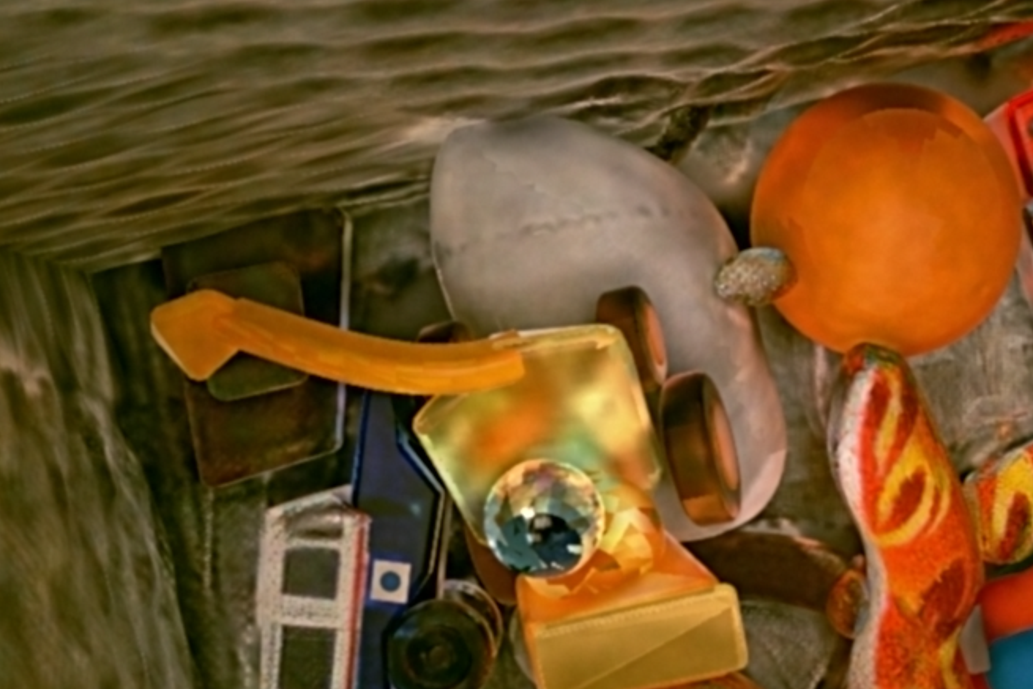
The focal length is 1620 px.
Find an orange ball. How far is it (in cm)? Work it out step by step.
Position in the image: (853, 177)
Edges: (752, 208), (1021, 228)
Span in pixels = √((1021 − 752)² + (228 − 208)²) = 270 px
Physical span ≈ 7.5 cm
Distance = focal length × physical span / span in pixels = 1620 × 7.5 / 270 = 45.0 cm
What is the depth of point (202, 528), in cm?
51.5
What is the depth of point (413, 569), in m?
0.46
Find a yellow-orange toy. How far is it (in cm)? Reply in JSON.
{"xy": [595, 620], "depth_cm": 39.8}
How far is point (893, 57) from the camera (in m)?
0.49
